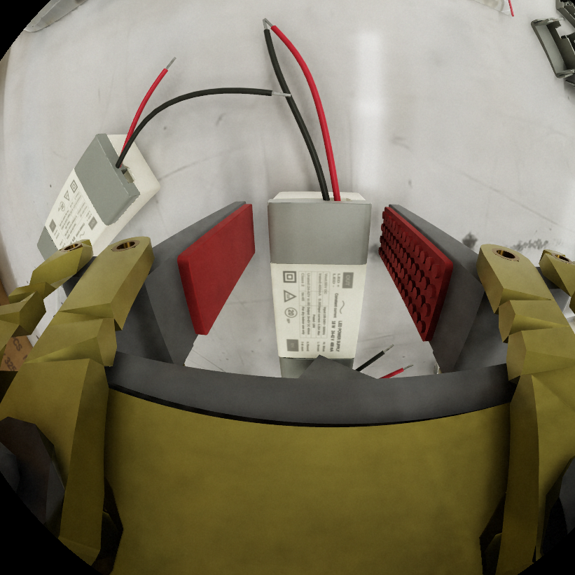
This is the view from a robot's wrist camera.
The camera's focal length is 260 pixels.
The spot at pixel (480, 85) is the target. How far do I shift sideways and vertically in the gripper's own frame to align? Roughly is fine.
right by 8 centimeters / up by 8 centimeters
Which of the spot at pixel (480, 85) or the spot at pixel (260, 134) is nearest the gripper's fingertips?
the spot at pixel (260, 134)
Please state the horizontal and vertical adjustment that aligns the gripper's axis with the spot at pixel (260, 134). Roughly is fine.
left by 3 centimeters / up by 4 centimeters
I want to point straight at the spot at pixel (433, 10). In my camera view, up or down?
up
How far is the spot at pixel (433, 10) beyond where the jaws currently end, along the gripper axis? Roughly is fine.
2 centimeters
